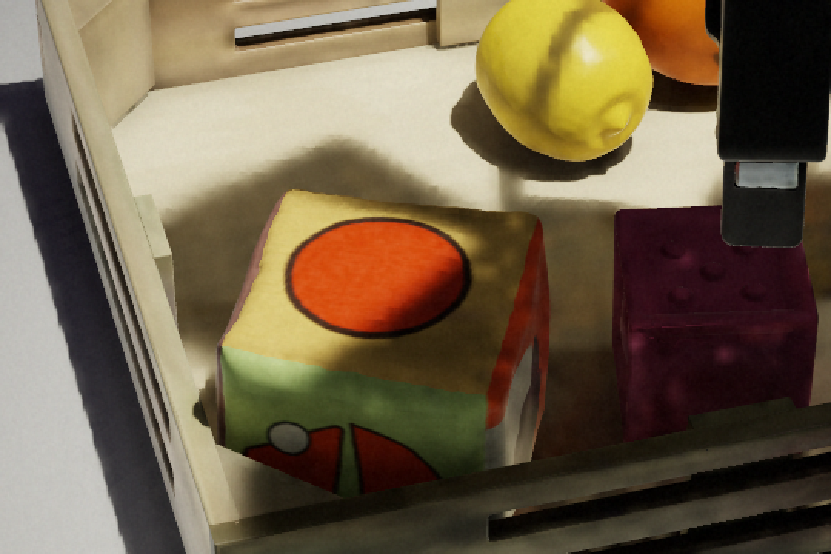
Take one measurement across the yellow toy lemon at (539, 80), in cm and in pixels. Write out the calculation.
Real span ≈ 5.8 cm
Opposite edges: (477, 80), (652, 80)
Apparent span = 652 - 477 = 175 px
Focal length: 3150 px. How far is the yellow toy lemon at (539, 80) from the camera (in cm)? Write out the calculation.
Distance from the camera = focal length * real span / apparent span = 3150 * 5.8 / 175 = 104.4 cm
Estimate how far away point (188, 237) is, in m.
1.008
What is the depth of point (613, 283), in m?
0.990
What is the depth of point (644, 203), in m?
1.022
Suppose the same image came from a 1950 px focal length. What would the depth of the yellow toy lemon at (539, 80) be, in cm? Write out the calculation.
Distance from the camera = focal length * real span / apparent span = 1950 * 5.8 / 175 = 64.6 cm
